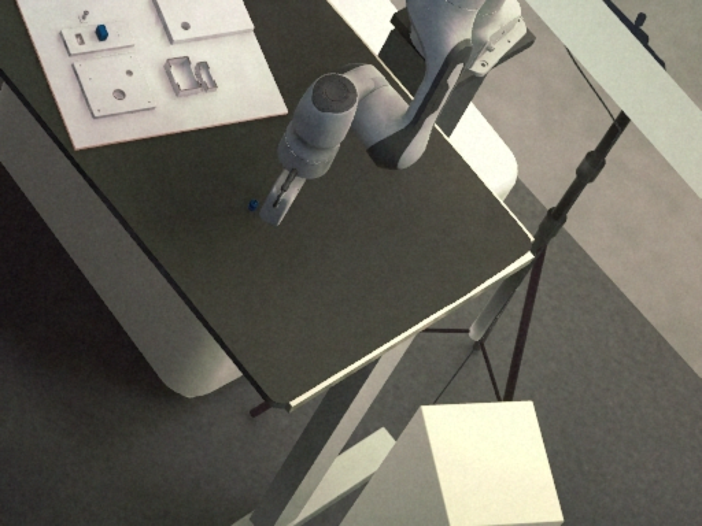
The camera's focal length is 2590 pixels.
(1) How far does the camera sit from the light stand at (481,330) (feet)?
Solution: Close to 15.3 feet.
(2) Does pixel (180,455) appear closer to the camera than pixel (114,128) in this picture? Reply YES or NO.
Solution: NO.
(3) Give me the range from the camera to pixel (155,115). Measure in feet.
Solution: Pixel (155,115) sits about 13.9 feet away.
